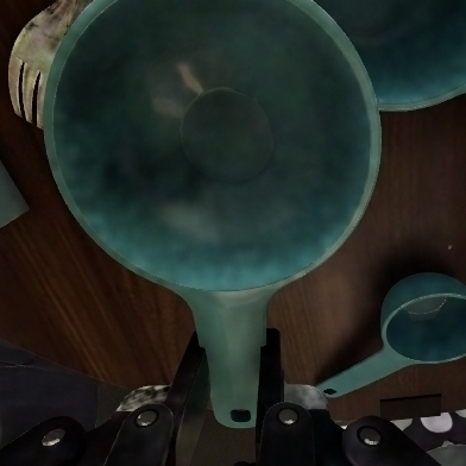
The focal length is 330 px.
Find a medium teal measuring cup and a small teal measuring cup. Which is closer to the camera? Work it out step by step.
Medium teal measuring cup: pixel (238, 102), depth ≈ 10.8 cm
Small teal measuring cup: pixel (416, 333), depth ≈ 22.5 cm
Comparison: 10.8 < 22.5
Answer: medium teal measuring cup
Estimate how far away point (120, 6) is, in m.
0.07
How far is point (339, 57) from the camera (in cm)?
7.6
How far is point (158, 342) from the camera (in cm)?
24.5
